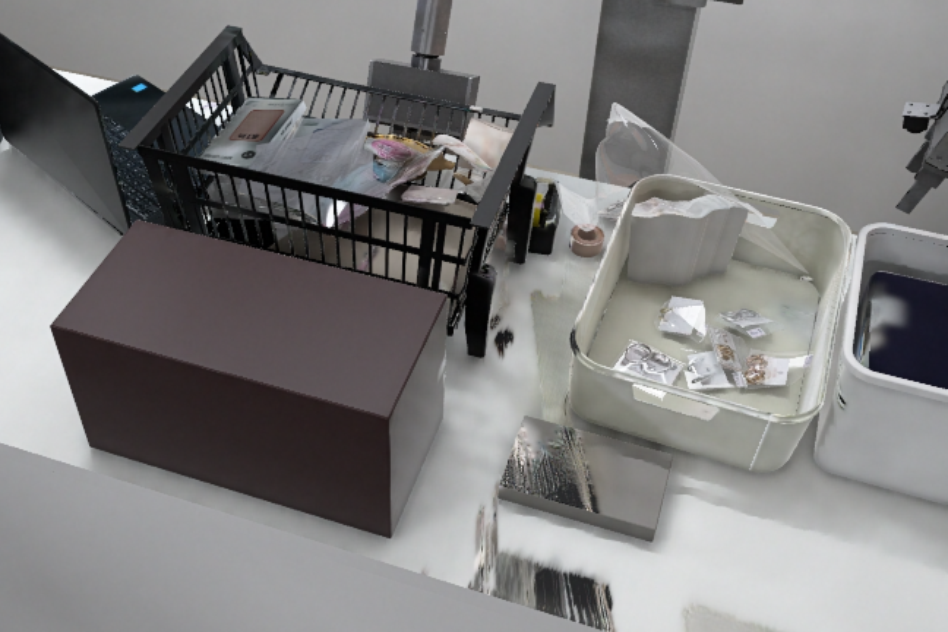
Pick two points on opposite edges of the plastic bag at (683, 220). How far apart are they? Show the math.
True span ≈ 16.8 cm
Edge pixels: (633, 282), (717, 180)
Apparent span = √((717 − 633)² + (282 − 180)²) = 132 px
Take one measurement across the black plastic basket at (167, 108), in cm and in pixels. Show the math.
True span ≈ 48.6 cm
Edge pixels: (178, 78), (531, 228)
Apparent span = √((531 − 178)² + (228 − 78)²) = 384 px
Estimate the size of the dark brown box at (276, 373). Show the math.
True span ≈ 42.5 cm
Edge pixels: (63, 308), (440, 423)
Apparent span = √((440 − 63)² + (423 − 308)²) = 394 px
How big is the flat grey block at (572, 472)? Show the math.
True span ≈ 17.2 cm
Edge pixels: (509, 455), (663, 498)
Apparent span = √((663 − 509)² + (498 − 455)²) = 160 px
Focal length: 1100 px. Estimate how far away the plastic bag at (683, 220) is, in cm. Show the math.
Depth = focal length × true span / apparent span = 1100 × 16.8 / 132 = 140.0 cm
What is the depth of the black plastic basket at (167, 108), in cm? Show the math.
Depth = focal length × true span / apparent span = 1100 × 48.6 / 384 = 139.2 cm
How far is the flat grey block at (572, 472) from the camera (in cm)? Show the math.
Depth = focal length × true span / apparent span = 1100 × 17.2 / 160 = 118.2 cm
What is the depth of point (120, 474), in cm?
124.7
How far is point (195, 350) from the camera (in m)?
1.105
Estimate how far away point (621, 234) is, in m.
1.405
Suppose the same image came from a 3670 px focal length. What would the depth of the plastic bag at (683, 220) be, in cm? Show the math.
Depth = focal length × true span / apparent span = 3670 × 16.8 / 132 = 467.1 cm
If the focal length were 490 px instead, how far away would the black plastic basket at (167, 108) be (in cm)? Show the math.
Depth = focal length × true span / apparent span = 490 × 48.6 / 384 = 62.0 cm
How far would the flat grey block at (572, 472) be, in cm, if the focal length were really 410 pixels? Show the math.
Depth = focal length × true span / apparent span = 410 × 17.2 / 160 = 44.1 cm
